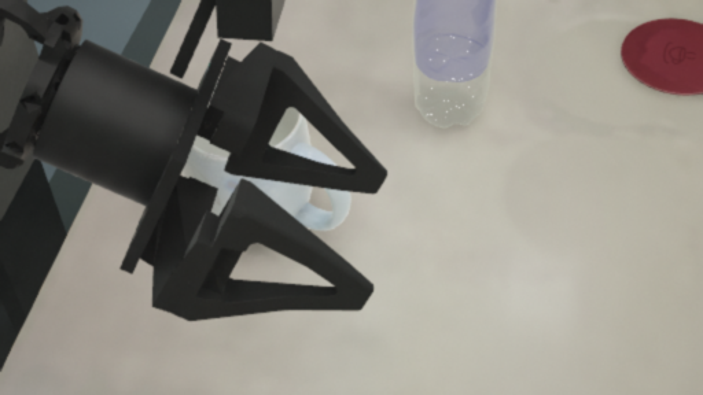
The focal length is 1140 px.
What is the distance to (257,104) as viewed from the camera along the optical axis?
0.508 metres

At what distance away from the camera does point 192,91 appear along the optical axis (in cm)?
50.2

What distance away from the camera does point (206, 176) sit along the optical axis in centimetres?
73.8

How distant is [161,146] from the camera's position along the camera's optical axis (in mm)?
483

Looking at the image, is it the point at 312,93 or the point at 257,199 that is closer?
the point at 257,199

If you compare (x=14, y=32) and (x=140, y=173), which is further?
(x=14, y=32)

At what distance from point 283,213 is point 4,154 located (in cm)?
13.2

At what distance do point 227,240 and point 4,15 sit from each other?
12.9cm

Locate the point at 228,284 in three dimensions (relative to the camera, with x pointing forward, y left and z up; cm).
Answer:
(48.7, 5.2, -3.7)

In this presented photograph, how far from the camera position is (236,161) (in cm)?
57.1

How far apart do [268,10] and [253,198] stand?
0.074 metres

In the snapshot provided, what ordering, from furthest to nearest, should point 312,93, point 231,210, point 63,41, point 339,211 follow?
point 339,211, point 312,93, point 63,41, point 231,210

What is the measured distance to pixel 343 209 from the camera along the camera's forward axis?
0.749 meters

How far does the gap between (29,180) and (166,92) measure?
23.30 inches

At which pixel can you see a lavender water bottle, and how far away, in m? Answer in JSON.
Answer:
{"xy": [464, 67], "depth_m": 0.820}

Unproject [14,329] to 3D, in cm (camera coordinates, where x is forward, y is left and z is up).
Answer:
(107.7, 31.8, -12.5)

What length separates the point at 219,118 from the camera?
499 mm

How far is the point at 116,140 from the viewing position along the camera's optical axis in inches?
18.90
